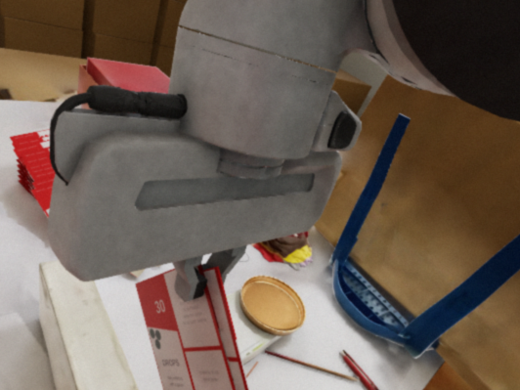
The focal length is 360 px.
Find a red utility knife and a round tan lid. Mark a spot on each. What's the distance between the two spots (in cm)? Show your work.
Red utility knife: at (367, 379), depth ≈ 70.3 cm
Round tan lid: at (281, 299), depth ≈ 76.9 cm
Difference across the image ≈ 21.8 cm
Depth difference = 76.9 - 70.3 = 6.6 cm
Straight-line distance = √(difference across the image² + depth difference²) = √(21.8² + 6.6²) = 22.8 cm
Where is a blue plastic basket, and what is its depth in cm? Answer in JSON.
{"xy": [366, 312], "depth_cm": 86.4}
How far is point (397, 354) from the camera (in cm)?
80.7
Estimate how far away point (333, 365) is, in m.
0.719
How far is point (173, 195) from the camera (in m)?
0.186
